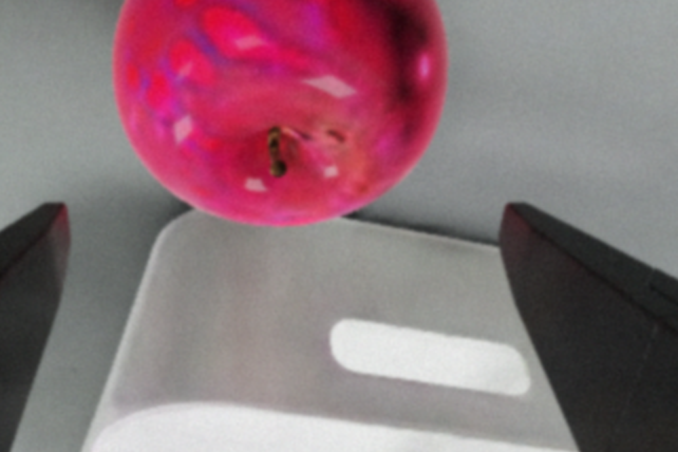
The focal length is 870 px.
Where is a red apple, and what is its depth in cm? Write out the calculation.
Location: (317, 68)
Opposite edges: (112, 57), (447, 57)
Apparent size = 447 - 112 = 335 px
Actual size ≈ 7.5 cm
Depth = focal length * actual size / apparent size = 870 * 7.5 / 335 = 19.5 cm
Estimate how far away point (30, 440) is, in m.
0.498
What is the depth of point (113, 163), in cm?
30.9
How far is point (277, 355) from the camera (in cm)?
27.6
